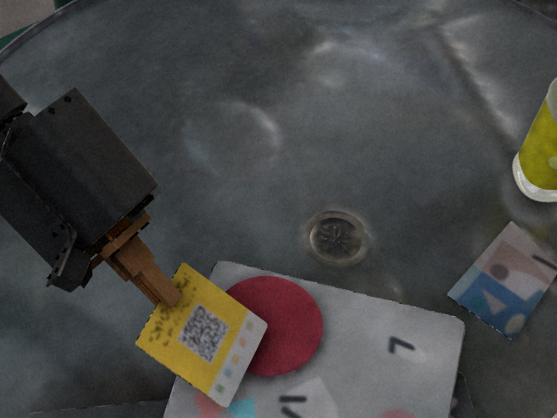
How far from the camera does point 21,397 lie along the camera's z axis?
2.422ft

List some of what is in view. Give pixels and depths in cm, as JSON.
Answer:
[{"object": "yellow qr code card", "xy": [205, 352], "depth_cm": 68.1}]

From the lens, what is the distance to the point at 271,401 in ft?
2.312

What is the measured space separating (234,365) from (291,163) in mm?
265

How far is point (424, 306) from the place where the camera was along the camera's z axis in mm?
817

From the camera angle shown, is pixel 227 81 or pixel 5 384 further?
pixel 227 81

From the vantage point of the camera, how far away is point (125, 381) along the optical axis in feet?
2.471

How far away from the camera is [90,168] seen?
0.607 m

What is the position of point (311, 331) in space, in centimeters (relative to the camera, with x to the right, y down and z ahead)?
(2.6, 9.8, 73.4)

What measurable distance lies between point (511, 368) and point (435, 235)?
0.144 meters

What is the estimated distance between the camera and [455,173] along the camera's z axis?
904 millimetres

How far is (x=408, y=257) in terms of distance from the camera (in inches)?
33.25

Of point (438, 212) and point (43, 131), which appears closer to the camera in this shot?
point (43, 131)

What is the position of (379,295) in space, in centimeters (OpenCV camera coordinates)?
(9.0, 7.7, 81.9)

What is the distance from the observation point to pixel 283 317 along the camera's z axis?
73.9 centimetres

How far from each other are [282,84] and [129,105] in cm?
15.9

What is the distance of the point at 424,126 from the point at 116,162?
0.412 meters
